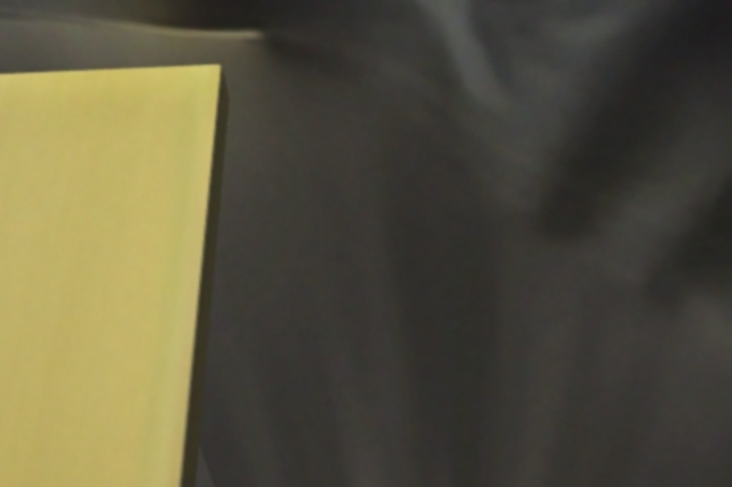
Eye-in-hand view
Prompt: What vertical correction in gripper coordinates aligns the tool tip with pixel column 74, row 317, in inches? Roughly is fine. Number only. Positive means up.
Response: -3

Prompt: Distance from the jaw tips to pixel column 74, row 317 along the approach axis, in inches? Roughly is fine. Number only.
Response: 13

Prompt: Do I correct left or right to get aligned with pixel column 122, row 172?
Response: left

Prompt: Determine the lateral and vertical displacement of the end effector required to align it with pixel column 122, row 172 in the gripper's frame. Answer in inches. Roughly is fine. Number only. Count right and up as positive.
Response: [-5, -1]

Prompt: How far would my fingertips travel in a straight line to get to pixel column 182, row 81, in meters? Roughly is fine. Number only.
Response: 0.43

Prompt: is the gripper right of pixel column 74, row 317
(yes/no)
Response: Yes.

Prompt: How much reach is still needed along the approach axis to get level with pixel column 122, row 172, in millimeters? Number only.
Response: 373

